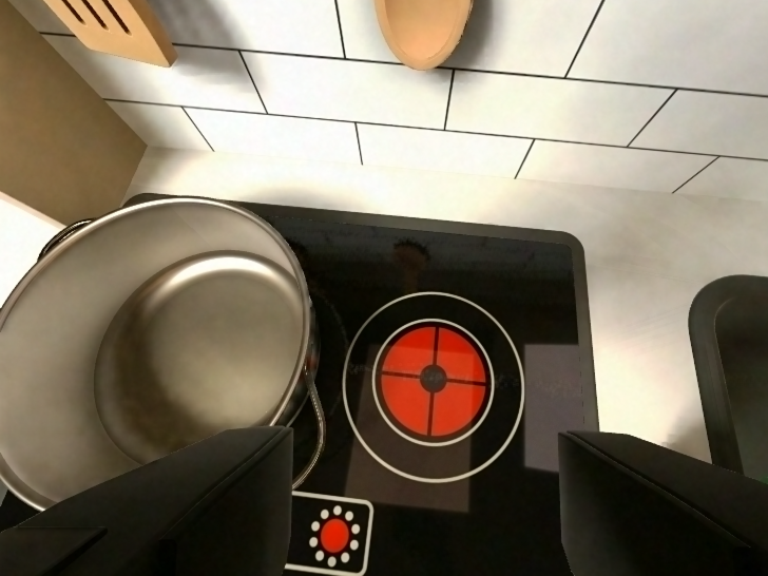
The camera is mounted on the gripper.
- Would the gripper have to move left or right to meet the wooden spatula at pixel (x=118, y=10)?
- left
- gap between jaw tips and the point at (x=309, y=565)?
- 0.12 m
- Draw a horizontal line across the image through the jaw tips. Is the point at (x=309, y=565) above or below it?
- below
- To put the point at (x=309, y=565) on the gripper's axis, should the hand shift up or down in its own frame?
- down
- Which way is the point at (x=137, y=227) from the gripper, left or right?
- left
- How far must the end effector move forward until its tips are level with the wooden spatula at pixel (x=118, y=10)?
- 0.04 m
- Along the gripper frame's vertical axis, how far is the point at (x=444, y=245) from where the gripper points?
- up by 0.07 m
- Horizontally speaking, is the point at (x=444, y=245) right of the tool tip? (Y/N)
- Y
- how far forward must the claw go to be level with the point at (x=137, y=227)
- 0.09 m
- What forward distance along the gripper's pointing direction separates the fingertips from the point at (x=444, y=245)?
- 0.13 m
